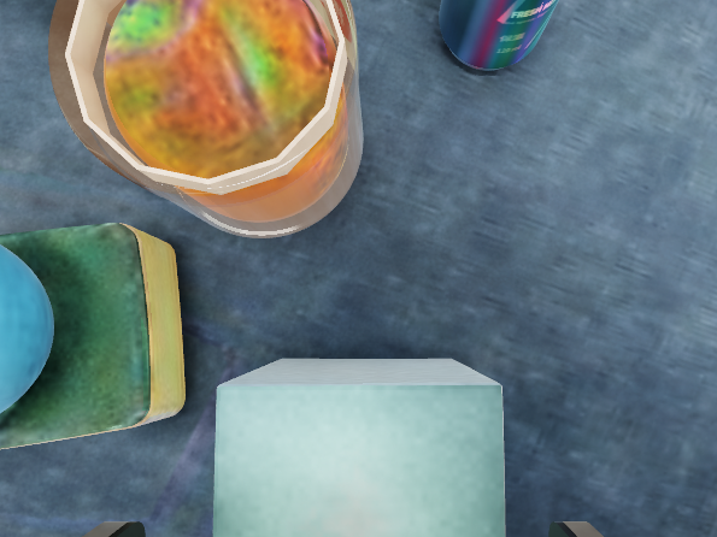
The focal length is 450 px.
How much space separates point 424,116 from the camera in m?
0.190

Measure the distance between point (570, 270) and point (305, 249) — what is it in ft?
0.358

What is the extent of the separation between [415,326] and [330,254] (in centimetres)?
4.5

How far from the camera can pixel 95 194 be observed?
193mm

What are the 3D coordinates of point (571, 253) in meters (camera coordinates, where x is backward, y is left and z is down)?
(-0.179, -0.088, -0.006)

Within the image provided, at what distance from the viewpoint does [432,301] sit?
180mm

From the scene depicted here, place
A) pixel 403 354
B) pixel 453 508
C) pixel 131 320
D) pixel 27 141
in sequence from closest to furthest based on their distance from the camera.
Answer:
pixel 453 508 → pixel 131 320 → pixel 403 354 → pixel 27 141

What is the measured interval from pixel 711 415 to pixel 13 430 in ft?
0.839

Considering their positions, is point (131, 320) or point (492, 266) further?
point (492, 266)

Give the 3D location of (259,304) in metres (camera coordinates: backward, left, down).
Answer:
(-0.184, 0.040, 0.015)

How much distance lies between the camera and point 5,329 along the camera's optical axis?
0.120 meters

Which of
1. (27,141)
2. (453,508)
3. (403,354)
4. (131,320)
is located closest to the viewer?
(453,508)

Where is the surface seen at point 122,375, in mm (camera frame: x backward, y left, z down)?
(-152, 79, 36)

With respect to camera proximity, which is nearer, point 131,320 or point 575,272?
point 131,320

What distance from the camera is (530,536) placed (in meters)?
0.166

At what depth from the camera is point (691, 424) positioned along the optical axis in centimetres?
16.8

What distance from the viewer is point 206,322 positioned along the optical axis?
184mm

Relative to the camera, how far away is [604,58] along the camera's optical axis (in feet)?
0.622

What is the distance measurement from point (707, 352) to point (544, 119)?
0.116 m

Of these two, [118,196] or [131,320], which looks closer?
[131,320]

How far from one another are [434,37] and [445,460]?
0.559ft

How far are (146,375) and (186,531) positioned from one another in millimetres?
71

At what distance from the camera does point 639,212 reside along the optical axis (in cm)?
18.0
